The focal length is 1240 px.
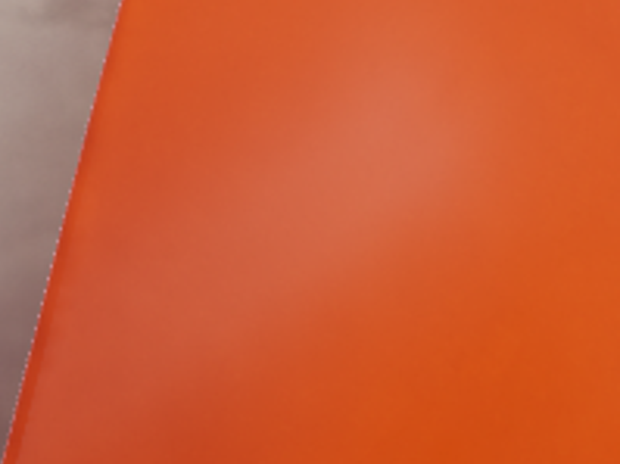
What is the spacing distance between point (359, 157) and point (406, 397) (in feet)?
0.120

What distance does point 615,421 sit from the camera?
0.545 feet

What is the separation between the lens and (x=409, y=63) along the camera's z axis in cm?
18.9

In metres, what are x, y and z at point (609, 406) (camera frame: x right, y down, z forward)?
(0.040, 0.023, 0.167)

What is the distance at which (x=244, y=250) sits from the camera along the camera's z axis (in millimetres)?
165

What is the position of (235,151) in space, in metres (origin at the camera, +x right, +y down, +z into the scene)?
(-0.010, -0.011, 0.173)

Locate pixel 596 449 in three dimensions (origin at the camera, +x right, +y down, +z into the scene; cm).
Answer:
(3.8, 2.9, 16.3)

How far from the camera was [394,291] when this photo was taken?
168mm

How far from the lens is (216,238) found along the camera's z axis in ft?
0.542

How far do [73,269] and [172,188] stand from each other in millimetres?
18

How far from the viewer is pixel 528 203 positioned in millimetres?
181

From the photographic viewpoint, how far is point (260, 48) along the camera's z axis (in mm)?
183

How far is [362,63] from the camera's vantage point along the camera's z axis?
0.187 metres

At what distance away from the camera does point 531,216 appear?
0.180 metres
